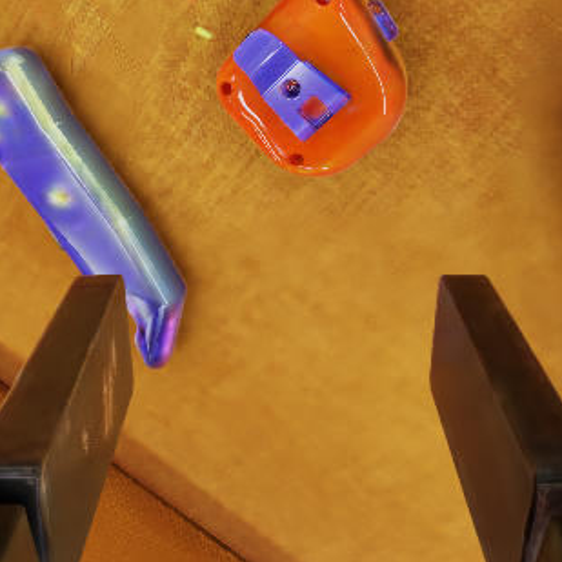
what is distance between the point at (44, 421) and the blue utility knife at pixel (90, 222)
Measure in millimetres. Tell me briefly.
About 175 millimetres apart.
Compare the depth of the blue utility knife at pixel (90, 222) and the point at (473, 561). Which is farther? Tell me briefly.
The point at (473, 561), I'd say.
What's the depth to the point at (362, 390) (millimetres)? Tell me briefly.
Depth: 273 millimetres.
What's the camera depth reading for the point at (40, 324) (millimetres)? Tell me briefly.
Roughly 300 millimetres from the viewpoint.
